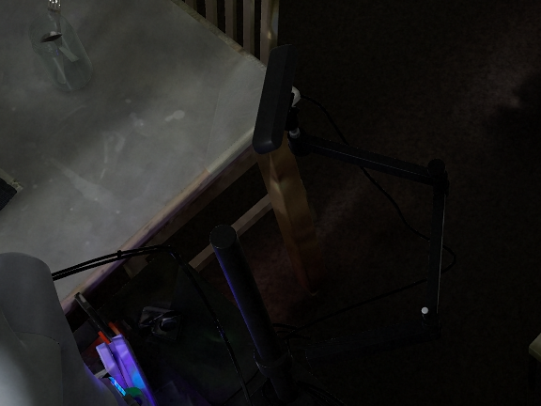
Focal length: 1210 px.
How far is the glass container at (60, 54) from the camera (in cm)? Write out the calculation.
Real size ≈ 14.4 cm
Edge pixels: (41, 15), (78, 89)
Size in pixels = √((78 − 41)² + (89 − 15)²) = 83 px
Depth = focal length × real size ÷ size in pixels = 1210 × 14.4 ÷ 83 = 209.9 cm
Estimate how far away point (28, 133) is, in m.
2.07
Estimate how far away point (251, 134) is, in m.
2.01
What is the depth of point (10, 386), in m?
1.36
